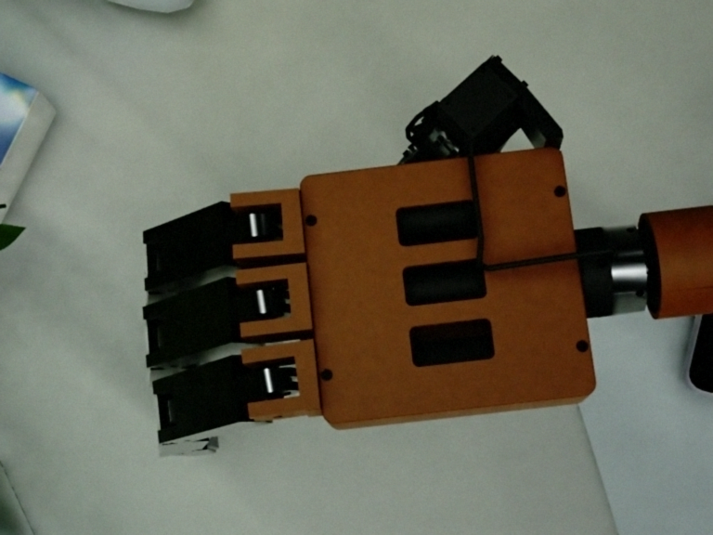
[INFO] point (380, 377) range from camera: 22.3 inches
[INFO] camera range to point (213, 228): 23.5 inches
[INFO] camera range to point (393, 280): 22.6 inches
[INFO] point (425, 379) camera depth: 22.2 inches
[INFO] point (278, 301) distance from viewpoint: 22.8 inches
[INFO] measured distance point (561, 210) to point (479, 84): 2.7 inches
